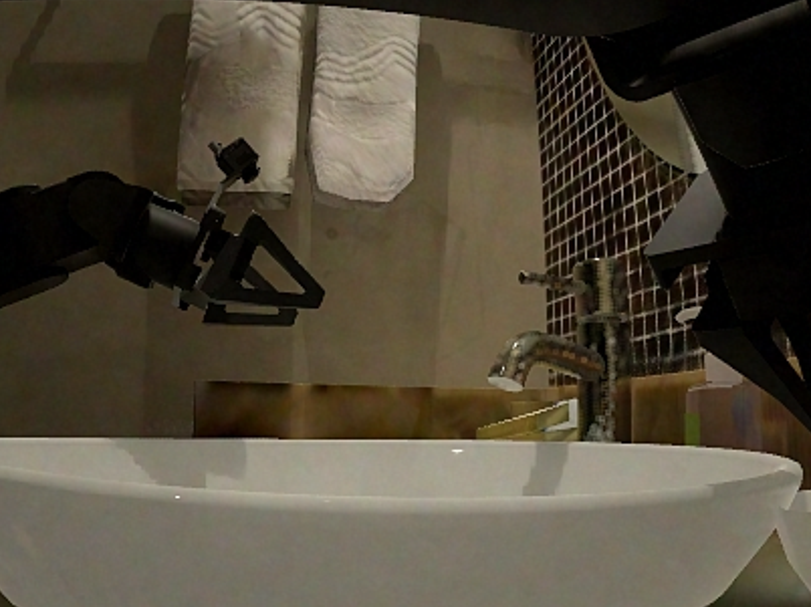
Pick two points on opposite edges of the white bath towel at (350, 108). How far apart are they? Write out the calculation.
Physical size ≈ 11.5 cm
Endpoints: (308, 106), (415, 112)
Size in pixels = √((415 - 308)² + (112 - 106)²) = 107 px
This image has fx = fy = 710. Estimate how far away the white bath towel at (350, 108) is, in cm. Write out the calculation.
Depth = focal length × physical size / size in pixels = 710 × 11.5 / 107 = 76.3 cm
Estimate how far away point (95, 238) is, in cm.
48.1
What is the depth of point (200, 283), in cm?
47.2
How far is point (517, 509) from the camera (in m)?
0.161
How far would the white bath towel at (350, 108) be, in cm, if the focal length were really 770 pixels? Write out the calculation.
Depth = focal length × physical size / size in pixels = 770 × 11.5 / 107 = 82.8 cm
